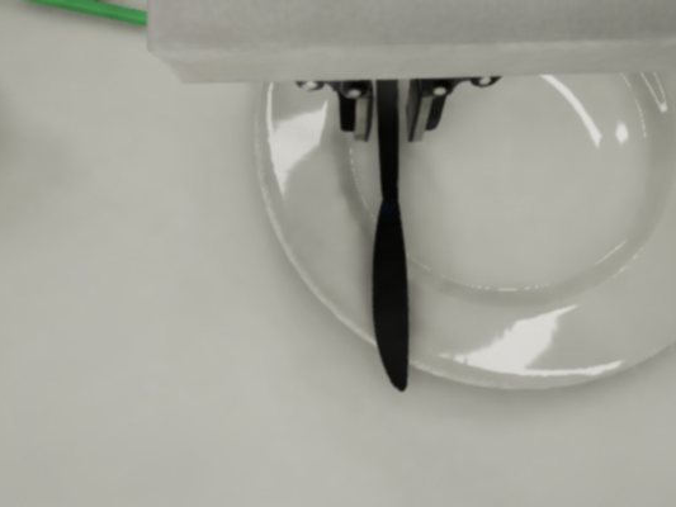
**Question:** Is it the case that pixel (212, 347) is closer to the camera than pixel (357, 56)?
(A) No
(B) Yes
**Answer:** (A) No

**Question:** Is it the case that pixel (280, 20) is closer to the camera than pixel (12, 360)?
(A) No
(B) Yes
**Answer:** (B) Yes

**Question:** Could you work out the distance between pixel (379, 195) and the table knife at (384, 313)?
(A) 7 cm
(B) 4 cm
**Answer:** (A) 7 cm

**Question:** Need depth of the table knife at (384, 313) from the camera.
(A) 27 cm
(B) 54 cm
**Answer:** (A) 27 cm

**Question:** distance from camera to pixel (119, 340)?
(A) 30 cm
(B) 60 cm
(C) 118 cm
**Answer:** (A) 30 cm

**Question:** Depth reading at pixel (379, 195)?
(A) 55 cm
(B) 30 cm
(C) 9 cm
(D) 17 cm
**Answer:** (B) 30 cm

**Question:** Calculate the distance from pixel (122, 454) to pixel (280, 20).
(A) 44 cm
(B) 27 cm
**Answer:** (B) 27 cm

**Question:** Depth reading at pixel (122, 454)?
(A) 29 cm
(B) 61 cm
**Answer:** (A) 29 cm

